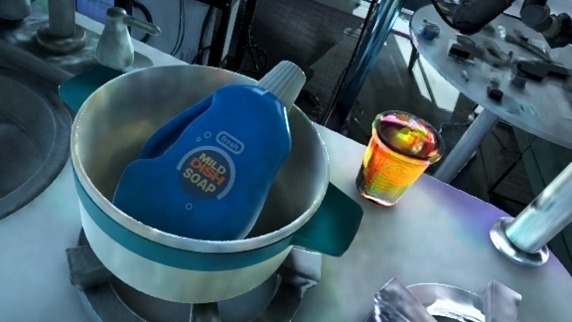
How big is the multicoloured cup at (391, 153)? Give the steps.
Real size ~ 6.9 cm
Opposite edges: (357, 188), (424, 120)
Size in the image = sqrt((424 - 357)**2 + (188 - 120)**2) = 95 px
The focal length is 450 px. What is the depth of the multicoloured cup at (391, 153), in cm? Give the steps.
Distance = focal length * real size / size in the image = 450 * 6.9 / 95 = 32.7 cm
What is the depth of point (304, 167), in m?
0.248
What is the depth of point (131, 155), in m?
0.271
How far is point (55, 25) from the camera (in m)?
0.345
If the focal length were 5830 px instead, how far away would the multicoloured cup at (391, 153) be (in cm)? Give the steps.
Distance = focal length * real size / size in the image = 5830 * 6.9 / 95 = 423.4 cm
